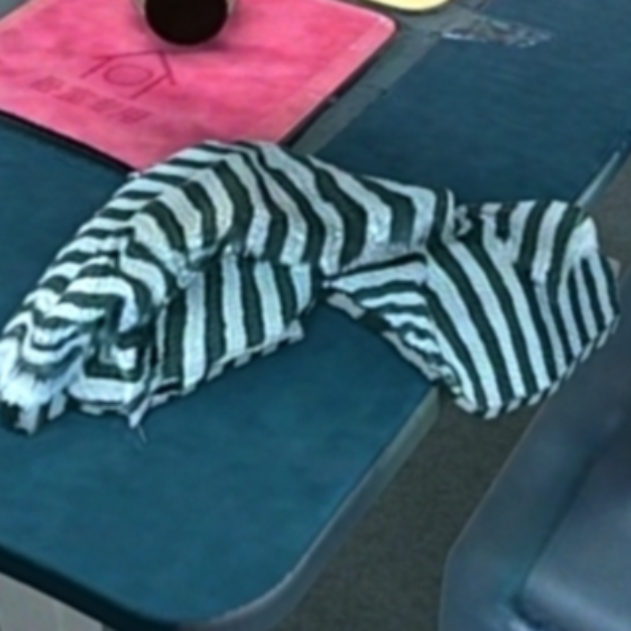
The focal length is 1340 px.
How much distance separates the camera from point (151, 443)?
0.741 metres

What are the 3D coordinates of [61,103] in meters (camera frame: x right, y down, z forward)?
(-0.185, -0.154, 0.975)

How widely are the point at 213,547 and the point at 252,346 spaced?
0.141 m

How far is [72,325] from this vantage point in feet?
2.484

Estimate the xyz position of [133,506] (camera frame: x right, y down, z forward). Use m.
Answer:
(-0.095, 0.100, 0.708)

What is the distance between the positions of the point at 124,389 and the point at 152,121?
0.890ft

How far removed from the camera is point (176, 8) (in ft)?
3.320

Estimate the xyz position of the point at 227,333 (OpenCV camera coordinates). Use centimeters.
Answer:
(-5.2, 1.1, 78.7)

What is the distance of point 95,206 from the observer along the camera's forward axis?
89.7 centimetres

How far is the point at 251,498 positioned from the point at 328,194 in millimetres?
222

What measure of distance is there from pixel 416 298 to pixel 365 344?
1.62 inches

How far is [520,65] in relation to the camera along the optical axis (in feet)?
3.393

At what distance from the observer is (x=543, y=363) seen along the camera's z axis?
80.6 centimetres

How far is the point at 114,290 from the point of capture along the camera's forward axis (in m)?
0.774

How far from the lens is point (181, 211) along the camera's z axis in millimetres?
820

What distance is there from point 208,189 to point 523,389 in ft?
0.757

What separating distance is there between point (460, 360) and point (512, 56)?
0.358 metres

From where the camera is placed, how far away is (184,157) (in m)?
0.875
